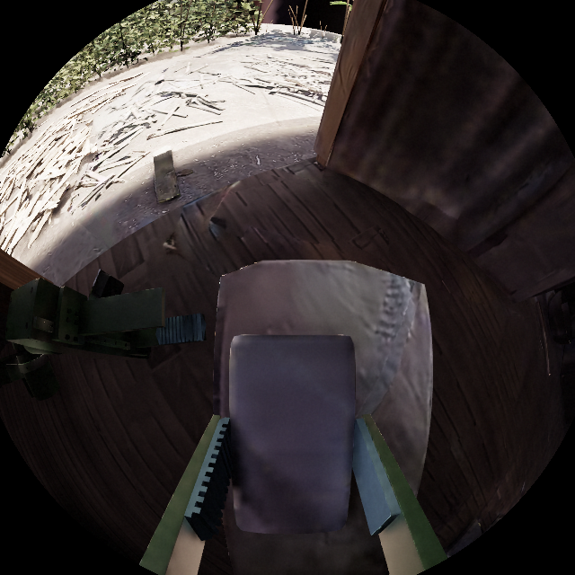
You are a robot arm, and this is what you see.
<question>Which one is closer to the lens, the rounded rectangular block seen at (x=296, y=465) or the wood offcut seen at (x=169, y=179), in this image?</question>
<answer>The rounded rectangular block</answer>
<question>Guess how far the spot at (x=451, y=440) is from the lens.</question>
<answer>About 24.1 centimetres</answer>
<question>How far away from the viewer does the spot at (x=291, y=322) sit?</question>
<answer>About 13.5 centimetres</answer>
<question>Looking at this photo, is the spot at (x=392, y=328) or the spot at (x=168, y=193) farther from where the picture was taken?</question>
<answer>The spot at (x=168, y=193)</answer>
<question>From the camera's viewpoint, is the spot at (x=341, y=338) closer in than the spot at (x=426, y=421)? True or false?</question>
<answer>True</answer>
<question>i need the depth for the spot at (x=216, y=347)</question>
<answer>About 12.9 centimetres</answer>
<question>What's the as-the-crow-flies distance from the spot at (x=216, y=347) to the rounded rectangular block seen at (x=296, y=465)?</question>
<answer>About 8.6 centimetres</answer>
